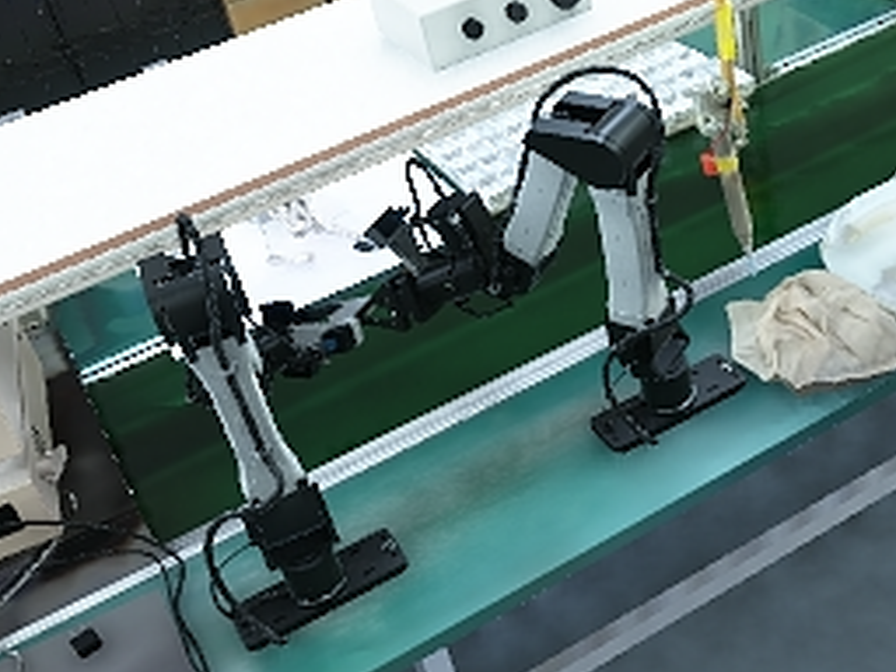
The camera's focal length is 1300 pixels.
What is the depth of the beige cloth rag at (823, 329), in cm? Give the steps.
Actual size: about 20.3 cm
Edges: (735, 356), (886, 311)
Size in the image = sqrt((886 - 735)^2 + (356 - 311)^2) = 158 px
Distance from the camera = focal length * actual size / size in the image = 1300 * 20.3 / 158 = 167.0 cm
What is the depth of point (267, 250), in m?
2.099
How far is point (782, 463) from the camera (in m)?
2.597
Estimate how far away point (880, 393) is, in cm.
161.2
